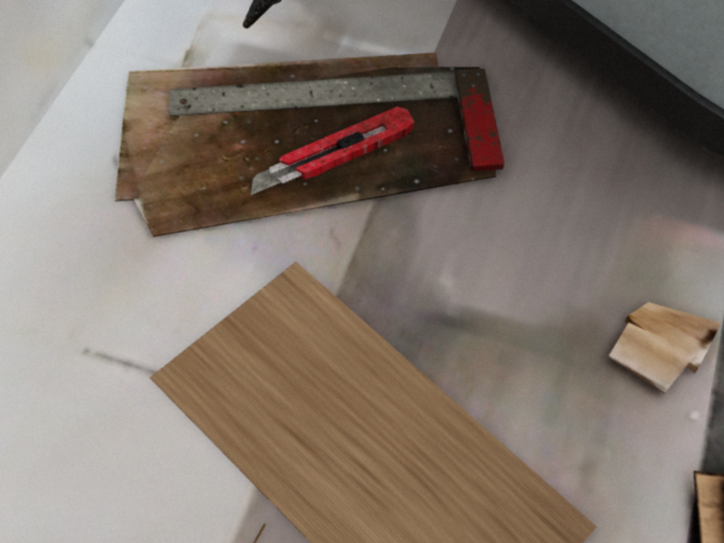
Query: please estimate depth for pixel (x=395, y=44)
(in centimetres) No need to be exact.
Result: 98 centimetres.
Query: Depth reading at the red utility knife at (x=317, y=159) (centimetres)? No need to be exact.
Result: 88 centimetres.
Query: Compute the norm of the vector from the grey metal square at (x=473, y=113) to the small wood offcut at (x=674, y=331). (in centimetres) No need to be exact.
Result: 27 centimetres.
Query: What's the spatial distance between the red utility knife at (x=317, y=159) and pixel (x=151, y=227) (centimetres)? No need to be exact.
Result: 16 centimetres.
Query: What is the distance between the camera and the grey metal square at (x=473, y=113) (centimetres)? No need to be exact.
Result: 91 centimetres.
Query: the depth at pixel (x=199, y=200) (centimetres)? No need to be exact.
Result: 87 centimetres.
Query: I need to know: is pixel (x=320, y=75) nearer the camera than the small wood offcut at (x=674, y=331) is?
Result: Nope.
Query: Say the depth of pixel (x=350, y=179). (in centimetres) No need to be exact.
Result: 88 centimetres.
